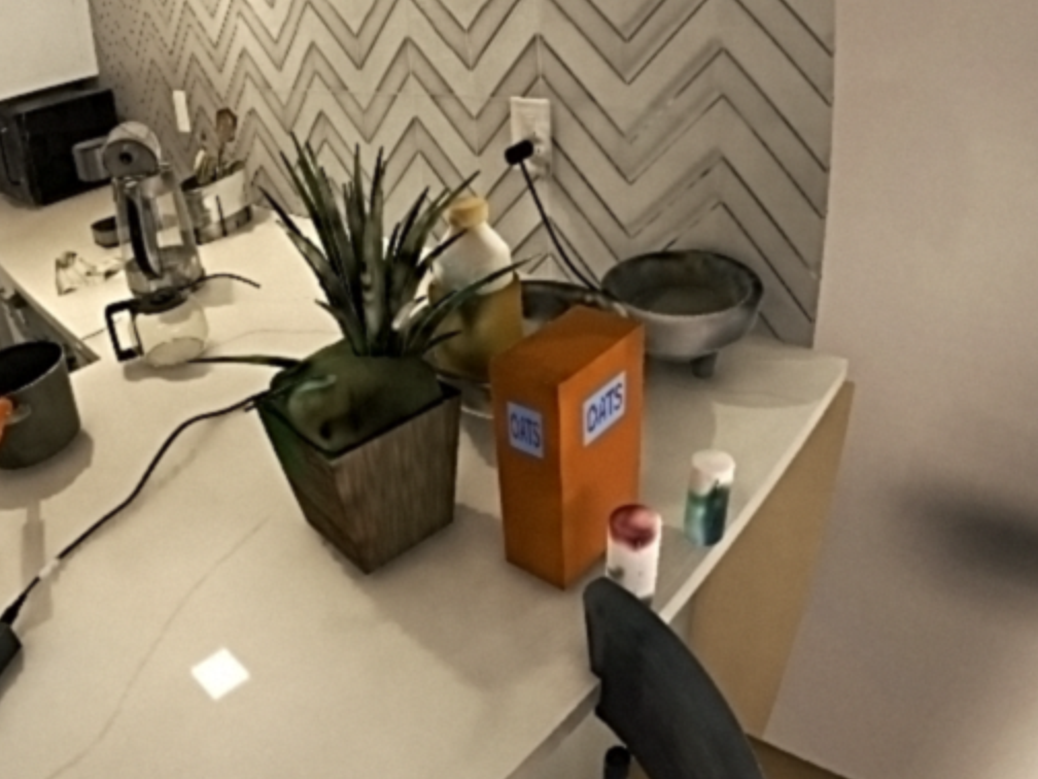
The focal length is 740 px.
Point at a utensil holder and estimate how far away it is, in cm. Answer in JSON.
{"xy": [227, 188], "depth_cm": 161.3}
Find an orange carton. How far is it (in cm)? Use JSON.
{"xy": [544, 487], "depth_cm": 57.4}
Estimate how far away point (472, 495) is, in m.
0.744
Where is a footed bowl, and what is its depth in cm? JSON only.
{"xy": [678, 318], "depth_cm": 85.1}
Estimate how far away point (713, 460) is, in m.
0.618
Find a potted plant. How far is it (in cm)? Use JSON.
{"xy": [394, 481], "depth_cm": 62.2}
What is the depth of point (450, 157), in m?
1.308
